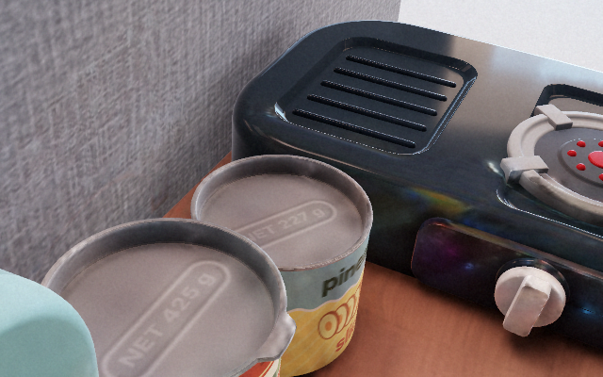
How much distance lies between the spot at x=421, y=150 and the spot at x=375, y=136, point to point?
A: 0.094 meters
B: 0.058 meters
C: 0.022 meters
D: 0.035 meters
C
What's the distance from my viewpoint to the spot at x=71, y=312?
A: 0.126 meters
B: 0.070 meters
A
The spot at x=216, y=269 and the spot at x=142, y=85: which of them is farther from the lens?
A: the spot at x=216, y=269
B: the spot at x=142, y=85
B
